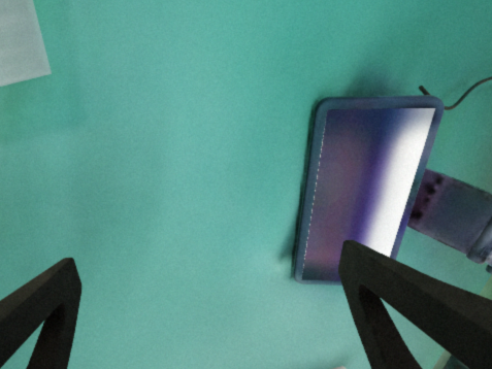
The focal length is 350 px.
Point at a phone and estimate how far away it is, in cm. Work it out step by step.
Position in the image: (365, 139)
Edge pixels: (304, 181), (416, 196)
Apparent span = √((416 − 304)² + (196 − 181)²) = 113 px
Physical span ≈ 8.4 cm
Depth = focal length × physical span / apparent span = 350 × 8.4 / 113 = 26.0 cm
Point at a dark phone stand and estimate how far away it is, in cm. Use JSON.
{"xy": [437, 204], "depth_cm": 25.9}
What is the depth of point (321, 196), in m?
0.27
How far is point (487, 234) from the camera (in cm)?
23.8
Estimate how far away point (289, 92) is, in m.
0.22
